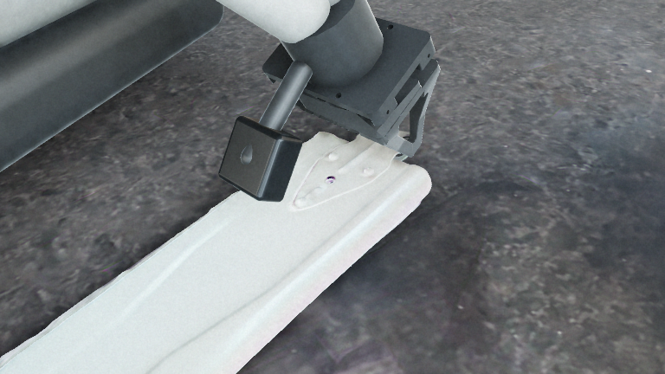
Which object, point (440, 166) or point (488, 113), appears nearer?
point (440, 166)

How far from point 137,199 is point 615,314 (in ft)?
1.106

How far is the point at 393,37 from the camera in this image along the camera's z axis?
1.194 feet

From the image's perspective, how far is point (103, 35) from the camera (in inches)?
16.92

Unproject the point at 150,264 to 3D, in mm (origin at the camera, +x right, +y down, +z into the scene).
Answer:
(-115, 49, 369)

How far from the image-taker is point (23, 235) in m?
0.422

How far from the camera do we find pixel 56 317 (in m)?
0.359

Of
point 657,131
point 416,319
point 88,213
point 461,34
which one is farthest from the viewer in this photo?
point 461,34

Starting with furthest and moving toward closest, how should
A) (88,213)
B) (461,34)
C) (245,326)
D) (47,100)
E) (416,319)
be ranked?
(461,34)
(88,213)
(47,100)
(416,319)
(245,326)

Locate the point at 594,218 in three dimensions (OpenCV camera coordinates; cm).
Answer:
(18.0, 2.2, 40.1)

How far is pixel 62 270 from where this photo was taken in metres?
0.391

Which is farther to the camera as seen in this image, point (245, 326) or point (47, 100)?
point (47, 100)

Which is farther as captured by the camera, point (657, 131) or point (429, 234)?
point (657, 131)

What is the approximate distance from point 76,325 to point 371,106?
8.35 inches

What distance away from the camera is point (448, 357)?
321 millimetres

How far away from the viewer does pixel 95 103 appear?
1.441ft

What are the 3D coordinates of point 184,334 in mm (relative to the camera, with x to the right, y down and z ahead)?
(-82, 82, 323)

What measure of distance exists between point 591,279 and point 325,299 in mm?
164

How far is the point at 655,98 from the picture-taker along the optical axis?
51.8 cm

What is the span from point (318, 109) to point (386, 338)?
15.5cm

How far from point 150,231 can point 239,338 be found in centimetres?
13.9

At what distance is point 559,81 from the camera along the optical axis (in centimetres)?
55.1

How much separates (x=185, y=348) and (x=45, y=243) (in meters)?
0.166
